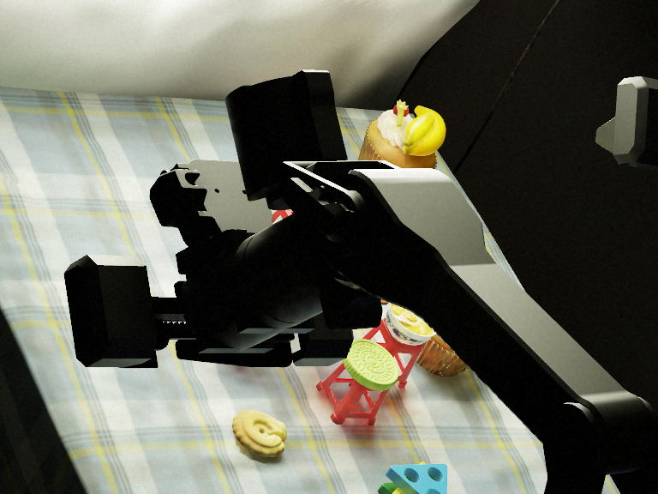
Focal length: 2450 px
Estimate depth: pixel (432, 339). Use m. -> 1.85 meters
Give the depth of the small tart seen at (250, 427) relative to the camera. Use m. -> 1.72 meters
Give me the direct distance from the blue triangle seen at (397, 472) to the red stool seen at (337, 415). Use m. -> 0.07 meters
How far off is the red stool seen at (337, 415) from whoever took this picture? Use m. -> 1.78 meters
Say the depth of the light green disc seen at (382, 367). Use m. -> 1.78 meters
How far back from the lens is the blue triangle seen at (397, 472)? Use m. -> 1.74 meters
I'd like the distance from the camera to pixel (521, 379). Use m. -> 1.22 meters
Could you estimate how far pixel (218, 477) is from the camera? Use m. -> 1.68 meters
